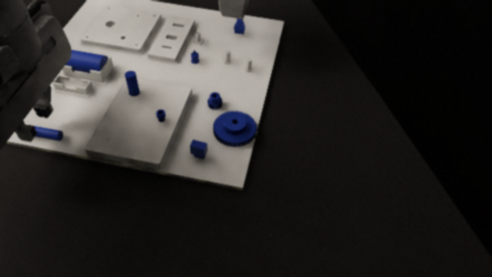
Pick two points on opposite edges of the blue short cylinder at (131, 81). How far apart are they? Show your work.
True size ≈ 4.0 cm
Opposite edges: (129, 71), (135, 96)
Size in pixels = √((135 - 129)² + (96 - 71)²) = 26 px
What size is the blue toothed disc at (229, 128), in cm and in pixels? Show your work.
True size ≈ 6.2 cm
Opposite edges: (213, 128), (256, 128)
Size in pixels = 256 - 213 = 43 px
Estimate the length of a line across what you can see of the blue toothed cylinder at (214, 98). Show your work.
True size ≈ 2.8 cm
Opposite edges: (214, 92), (214, 110)
Size in pixels = 110 - 92 = 18 px
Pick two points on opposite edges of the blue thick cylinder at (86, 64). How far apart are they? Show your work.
True size ≈ 3.0 cm
Opposite edges: (85, 72), (88, 53)
Size in pixels = √((88 - 85)² + (72 - 53)²) = 19 px
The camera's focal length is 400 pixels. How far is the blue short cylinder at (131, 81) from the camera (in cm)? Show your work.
Distance = focal length · true size / size in pixels = 400 · 4.0 / 26 = 61.5 cm
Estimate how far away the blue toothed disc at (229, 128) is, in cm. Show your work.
Distance = focal length · true size / size in pixels = 400 · 6.2 / 43 = 57.7 cm
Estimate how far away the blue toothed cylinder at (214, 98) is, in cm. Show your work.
Distance = focal length · true size / size in pixels = 400 · 2.8 / 18 = 62.2 cm
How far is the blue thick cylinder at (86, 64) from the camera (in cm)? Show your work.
Distance = focal length · true size / size in pixels = 400 · 3.0 / 19 = 63.2 cm
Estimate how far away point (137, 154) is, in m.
0.535
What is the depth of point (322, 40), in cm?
74.5
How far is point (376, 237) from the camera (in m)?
0.496
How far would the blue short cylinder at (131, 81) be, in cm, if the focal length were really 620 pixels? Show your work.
Distance = focal length · true size / size in pixels = 620 · 4.0 / 26 = 95.4 cm
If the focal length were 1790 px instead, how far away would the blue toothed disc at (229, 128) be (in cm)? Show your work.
Distance = focal length · true size / size in pixels = 1790 · 6.2 / 43 = 258.1 cm
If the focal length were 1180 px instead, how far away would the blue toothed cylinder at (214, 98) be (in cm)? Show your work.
Distance = focal length · true size / size in pixels = 1180 · 2.8 / 18 = 183.6 cm
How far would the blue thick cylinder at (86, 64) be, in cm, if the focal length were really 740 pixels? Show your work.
Distance = focal length · true size / size in pixels = 740 · 3.0 / 19 = 116.8 cm
